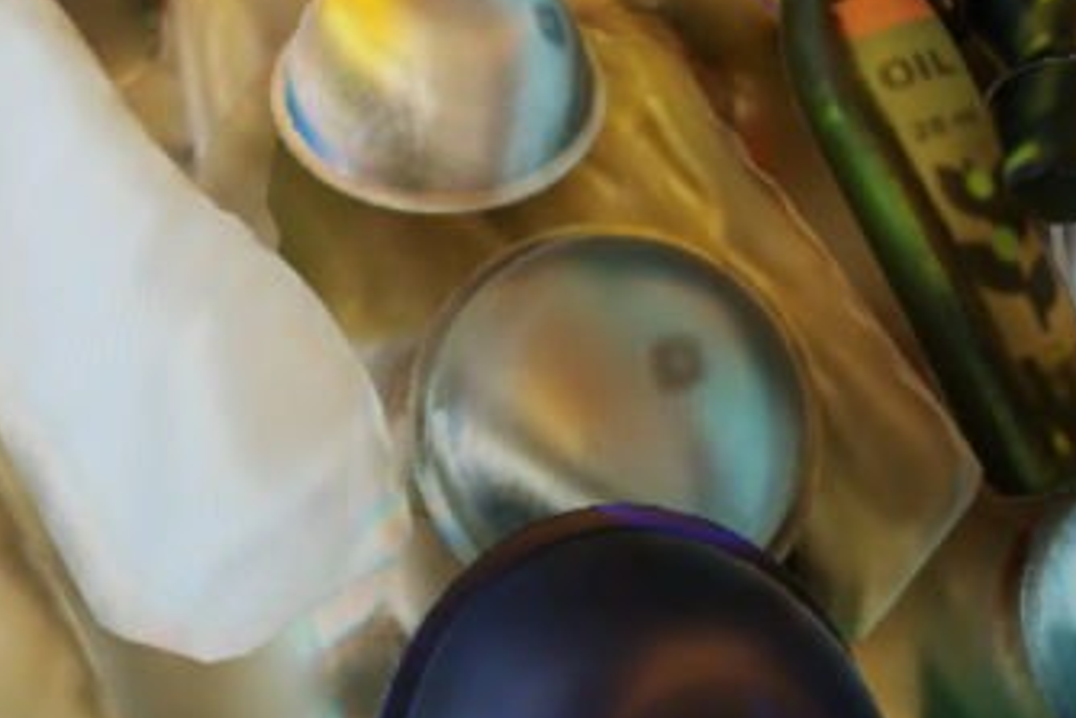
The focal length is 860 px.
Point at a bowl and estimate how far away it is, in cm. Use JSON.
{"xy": [616, 362], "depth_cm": 10.6}
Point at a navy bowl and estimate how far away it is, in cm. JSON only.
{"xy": [623, 700], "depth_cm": 7.5}
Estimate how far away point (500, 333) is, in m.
0.11
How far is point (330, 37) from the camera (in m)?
0.13
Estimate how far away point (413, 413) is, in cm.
12.3
